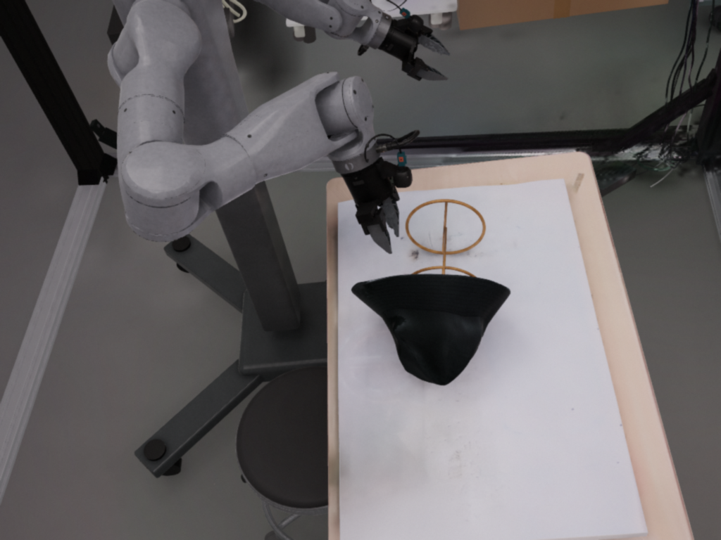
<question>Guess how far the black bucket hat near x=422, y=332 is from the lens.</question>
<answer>1.44 metres</answer>
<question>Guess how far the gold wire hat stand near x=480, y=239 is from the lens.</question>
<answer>1.69 metres</answer>
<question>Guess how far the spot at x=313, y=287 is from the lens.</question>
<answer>2.31 metres</answer>
